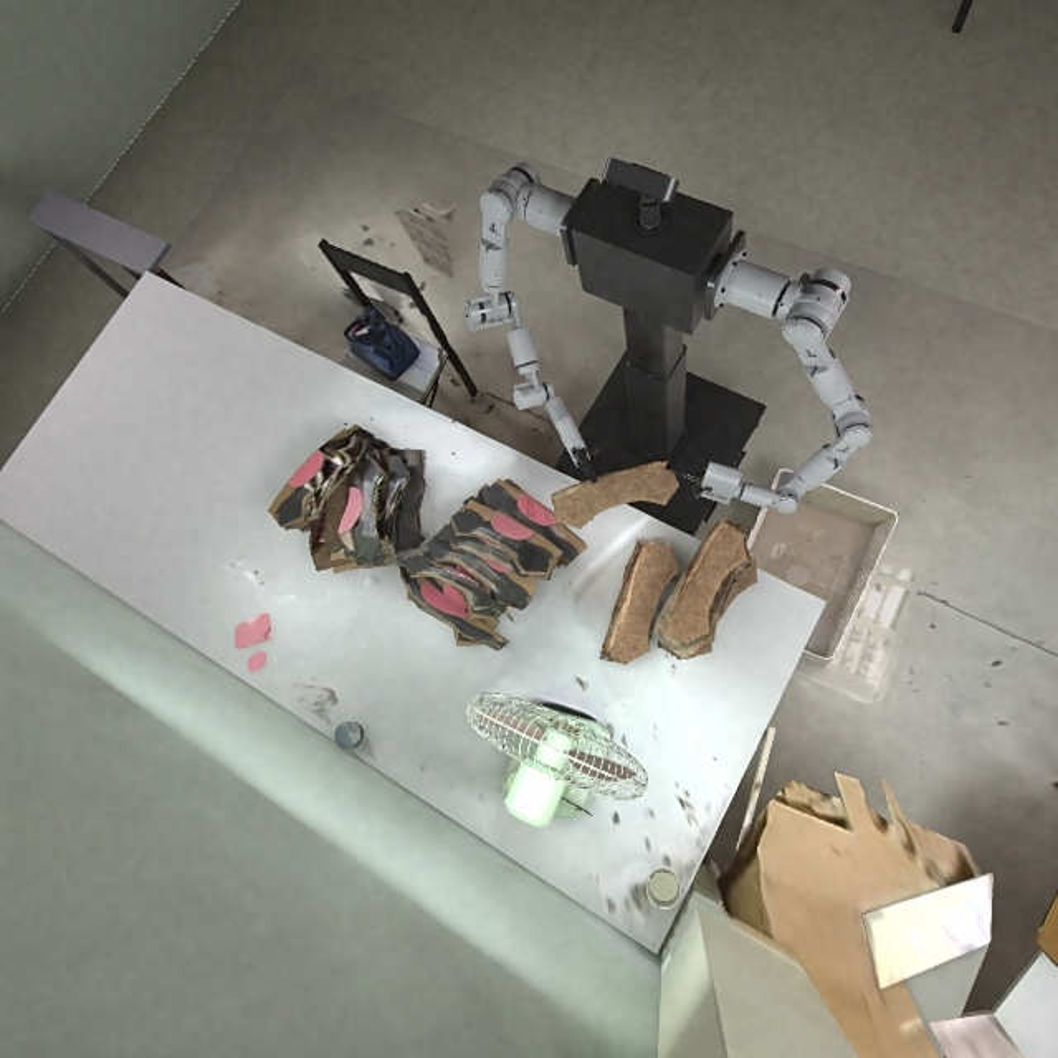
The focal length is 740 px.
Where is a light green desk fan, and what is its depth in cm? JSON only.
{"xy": [571, 752], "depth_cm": 161.7}
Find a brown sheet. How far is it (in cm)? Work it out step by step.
Pixel: (620, 485)
Edge pixels: (553, 512), (676, 478)
Size in pixels = sqrt((676 - 553)^2 + (512 - 478)^2) = 128 px
Physical size ≈ 34.4 cm
Distance = focal length * physical size / size in pixels = 740 * 34.4 / 128 = 198.9 cm
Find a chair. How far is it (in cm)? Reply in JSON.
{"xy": [420, 387], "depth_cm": 278.7}
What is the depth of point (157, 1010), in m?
0.690
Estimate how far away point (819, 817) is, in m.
1.835
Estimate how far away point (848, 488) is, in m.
2.798
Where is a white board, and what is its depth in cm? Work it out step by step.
Pixel: (954, 923)
Edge pixels: (869, 951), (991, 911)
Size in pixels = sqrt((991 - 869)^2 + (951 - 911)^2) = 128 px
Physical size ≈ 29.2 cm
Distance = focal length * physical size / size in pixels = 740 * 29.2 / 128 = 168.8 cm
